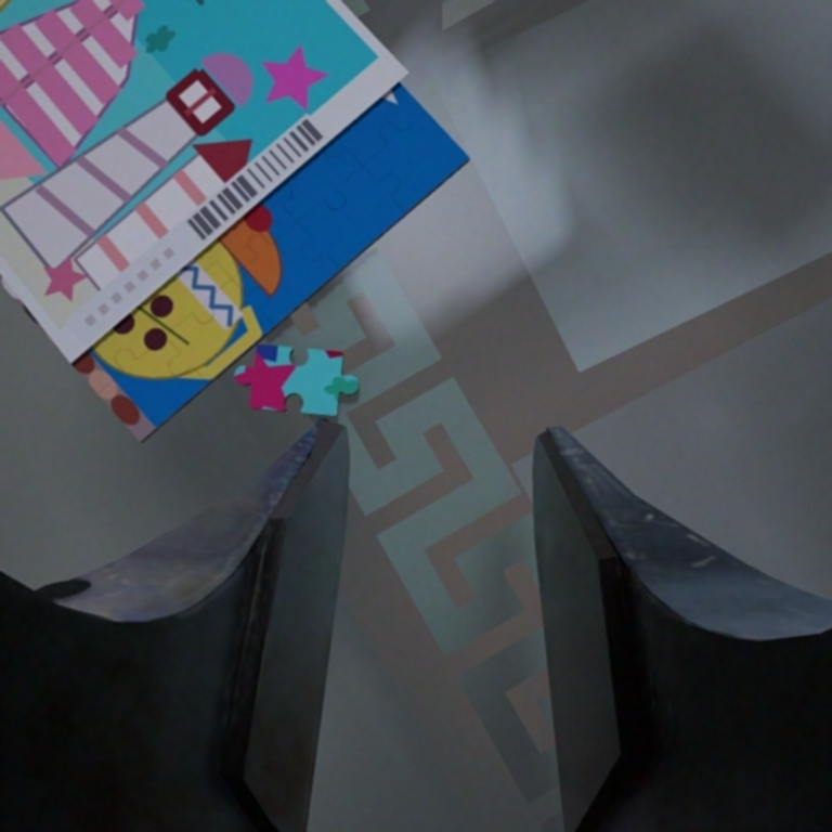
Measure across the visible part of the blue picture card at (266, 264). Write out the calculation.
Real span: about 10.2 cm
Opposite edges: (106, 403), (435, 120)
Apparent span = sqrt((435 - 106)^2 + (403 - 120)^2) = 434 px
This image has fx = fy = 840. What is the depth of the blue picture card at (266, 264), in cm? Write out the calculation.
Depth = focal length * real span / apparent span = 840 * 10.2 / 434 = 19.7 cm
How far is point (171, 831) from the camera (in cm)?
6.7
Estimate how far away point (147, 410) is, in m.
0.19
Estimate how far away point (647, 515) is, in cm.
10.0
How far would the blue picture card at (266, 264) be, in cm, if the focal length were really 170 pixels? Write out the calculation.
Depth = focal length * real span / apparent span = 170 * 10.2 / 434 = 4.0 cm
